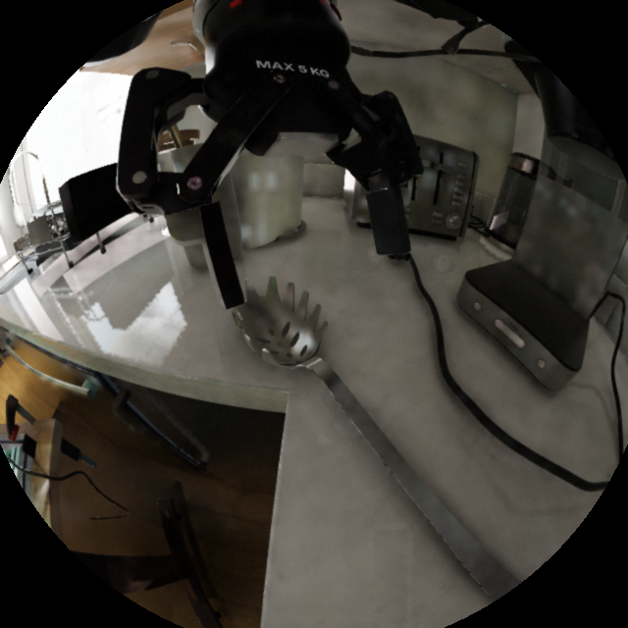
Input: Is the steel pasta server near x=253, y=324 set back farther from the camera than the dish rack near x=63, y=243? Format: JSON
Output: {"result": false}
Input: Quick one: depth of the power cord near x=485, y=421 in centimetres? No need to be exact. Format: JSON
Output: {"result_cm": 11}
Input: At what distance from the camera does pixel x=366, y=63 appear in centimetres? No need to be exact. Format: JSON
Output: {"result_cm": 36}
